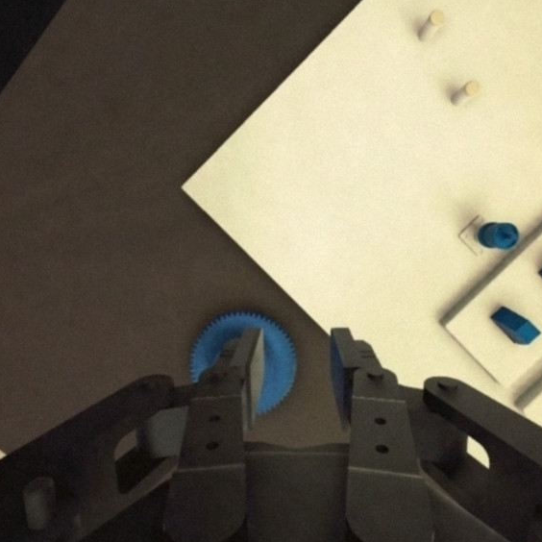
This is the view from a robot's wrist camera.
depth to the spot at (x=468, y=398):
0.101 metres
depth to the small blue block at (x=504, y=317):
0.211 metres
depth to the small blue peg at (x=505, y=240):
0.197 metres
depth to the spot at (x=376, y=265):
0.226 metres
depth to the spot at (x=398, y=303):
0.228 metres
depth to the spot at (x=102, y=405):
0.102 metres
